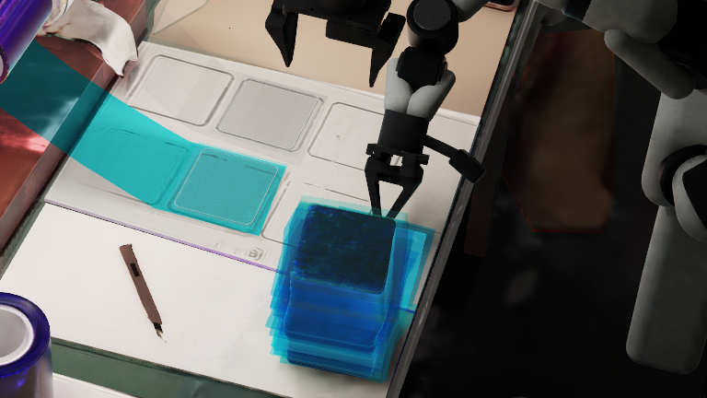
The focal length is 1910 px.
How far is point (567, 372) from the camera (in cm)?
325.3
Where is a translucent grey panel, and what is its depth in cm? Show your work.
Position in the image: (258, 109)
Edges: (226, 102), (312, 126)
Span in the image = sqrt((312 - 226)^2 + (126 - 102)^2) = 89 px
Actual span ≈ 12.3 cm
Depth = focal length * actual span / span in the image = 1910 * 12.3 / 89 = 264.0 cm
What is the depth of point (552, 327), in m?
3.33
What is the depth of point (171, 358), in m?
2.23
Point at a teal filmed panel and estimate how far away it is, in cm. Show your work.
Position in the image: (247, 197)
Edges: (181, 173), (272, 197)
Span in the image = sqrt((272 - 181)^2 + (197 - 173)^2) = 94 px
Actual span ≈ 12.3 cm
Depth = focal length * actual span / span in the image = 1910 * 12.3 / 94 = 249.9 cm
